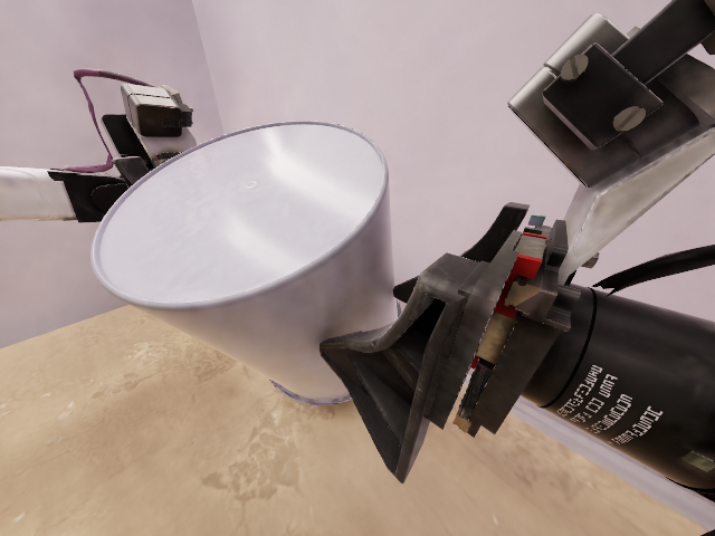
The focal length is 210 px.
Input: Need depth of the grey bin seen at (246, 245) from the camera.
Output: 4.5 in.
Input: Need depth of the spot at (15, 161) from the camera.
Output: 15.5 in.
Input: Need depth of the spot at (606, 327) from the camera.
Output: 2.8 in.
